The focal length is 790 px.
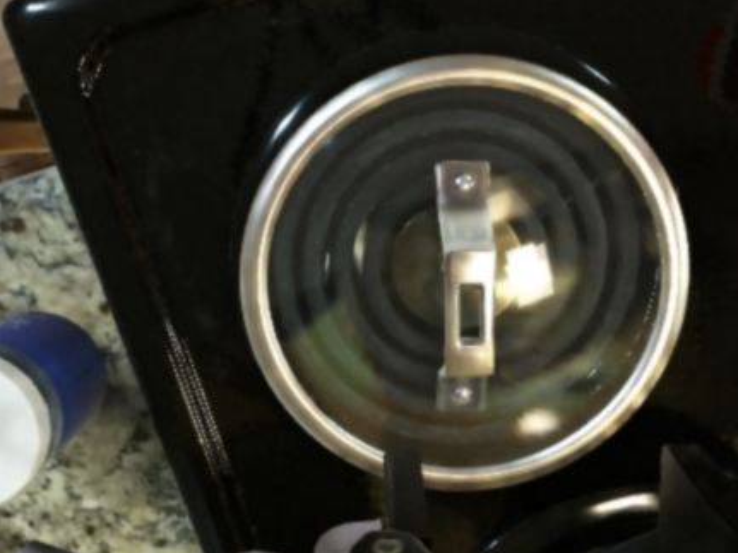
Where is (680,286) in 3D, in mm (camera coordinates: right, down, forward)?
(122, 4, 308)

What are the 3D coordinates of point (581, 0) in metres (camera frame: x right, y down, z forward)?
(0.084, -0.108, 0.310)

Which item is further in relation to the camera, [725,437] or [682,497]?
[725,437]

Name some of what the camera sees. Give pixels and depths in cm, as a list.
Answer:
- glass lid (497, 350): 30.9 cm
- blue jar (71, 353): 36.5 cm

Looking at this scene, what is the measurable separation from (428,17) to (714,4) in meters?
0.113

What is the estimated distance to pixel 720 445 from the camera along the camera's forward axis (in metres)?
0.342

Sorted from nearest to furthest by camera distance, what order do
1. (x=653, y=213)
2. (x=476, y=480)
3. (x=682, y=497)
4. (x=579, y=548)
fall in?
(x=682, y=497) < (x=653, y=213) < (x=476, y=480) < (x=579, y=548)

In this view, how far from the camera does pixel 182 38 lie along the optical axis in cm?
31.5

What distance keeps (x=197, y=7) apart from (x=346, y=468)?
201mm

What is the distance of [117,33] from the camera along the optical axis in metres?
0.312

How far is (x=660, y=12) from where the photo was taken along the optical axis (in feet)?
1.019

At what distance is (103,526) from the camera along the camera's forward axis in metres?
0.412

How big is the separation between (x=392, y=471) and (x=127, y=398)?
280mm

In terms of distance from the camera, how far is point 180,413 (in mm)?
337

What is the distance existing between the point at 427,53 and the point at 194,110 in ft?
0.314

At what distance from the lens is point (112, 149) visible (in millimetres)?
322

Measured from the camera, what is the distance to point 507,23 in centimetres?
31.2
